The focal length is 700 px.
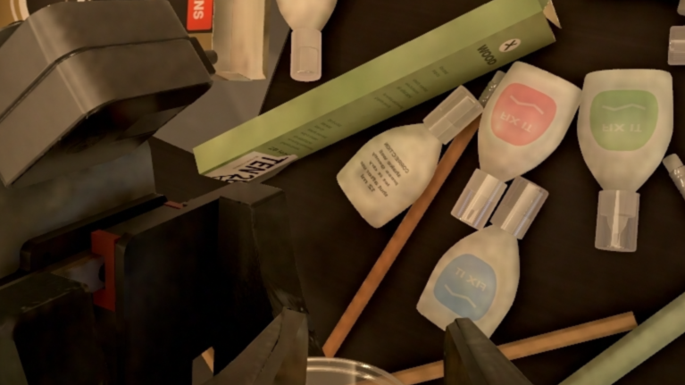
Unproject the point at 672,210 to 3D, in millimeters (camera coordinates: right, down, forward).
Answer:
(142, 8, 305)

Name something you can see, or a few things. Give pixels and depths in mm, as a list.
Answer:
- green label bottle [613, 131]: 300 mm
- green pencil carton [458, 47]: 312 mm
- blue label bottle [488, 288]: 312 mm
- pink label bottle [544, 102]: 314 mm

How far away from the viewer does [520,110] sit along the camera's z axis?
318 mm

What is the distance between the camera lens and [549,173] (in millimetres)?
328

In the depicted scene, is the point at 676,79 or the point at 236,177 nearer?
the point at 676,79

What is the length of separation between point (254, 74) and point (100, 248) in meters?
0.226

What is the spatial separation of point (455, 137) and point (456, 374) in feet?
0.778

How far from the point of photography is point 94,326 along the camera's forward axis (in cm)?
15.3

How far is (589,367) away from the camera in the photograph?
29.9 centimetres

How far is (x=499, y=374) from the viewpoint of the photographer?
10.7 centimetres

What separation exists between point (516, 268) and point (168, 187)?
0.213 m

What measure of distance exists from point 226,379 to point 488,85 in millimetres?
264

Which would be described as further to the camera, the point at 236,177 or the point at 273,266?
the point at 236,177

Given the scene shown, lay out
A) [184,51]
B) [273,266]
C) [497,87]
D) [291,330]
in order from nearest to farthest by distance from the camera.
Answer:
[291,330], [184,51], [273,266], [497,87]

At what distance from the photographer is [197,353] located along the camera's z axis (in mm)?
218

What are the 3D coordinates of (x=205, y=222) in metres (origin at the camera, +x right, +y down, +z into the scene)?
(-0.040, 0.009, 0.206)

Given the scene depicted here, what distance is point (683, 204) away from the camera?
0.994ft

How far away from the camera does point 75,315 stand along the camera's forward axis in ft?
0.486
